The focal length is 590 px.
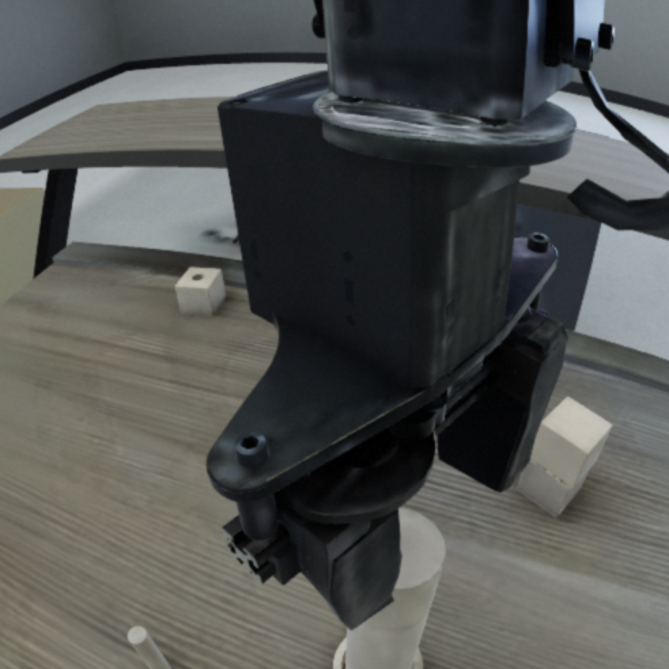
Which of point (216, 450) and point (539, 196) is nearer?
point (216, 450)

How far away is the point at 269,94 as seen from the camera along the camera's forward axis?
10.2cm

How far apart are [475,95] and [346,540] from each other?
7.2 centimetres

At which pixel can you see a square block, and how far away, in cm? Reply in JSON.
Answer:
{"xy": [208, 283], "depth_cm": 45.6}

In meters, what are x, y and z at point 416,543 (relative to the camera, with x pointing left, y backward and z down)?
(-0.025, -0.165, 0.061)

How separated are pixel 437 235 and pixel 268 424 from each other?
40mm

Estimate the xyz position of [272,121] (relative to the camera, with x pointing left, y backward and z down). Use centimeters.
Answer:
(0.9, -9.2, -3.5)

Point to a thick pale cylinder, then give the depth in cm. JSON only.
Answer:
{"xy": [374, 654], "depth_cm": 18.5}

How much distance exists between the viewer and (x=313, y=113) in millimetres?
87

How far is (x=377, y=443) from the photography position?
0.12 metres

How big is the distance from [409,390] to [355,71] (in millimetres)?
52

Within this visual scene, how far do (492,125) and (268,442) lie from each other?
58 millimetres

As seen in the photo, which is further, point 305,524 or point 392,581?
point 392,581

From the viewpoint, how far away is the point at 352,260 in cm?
9.5

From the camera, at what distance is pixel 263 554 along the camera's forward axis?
96 mm

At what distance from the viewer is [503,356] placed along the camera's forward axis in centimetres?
13.8

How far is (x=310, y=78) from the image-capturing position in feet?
0.36

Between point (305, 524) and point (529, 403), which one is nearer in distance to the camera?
point (305, 524)

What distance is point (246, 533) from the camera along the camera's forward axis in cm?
9.7
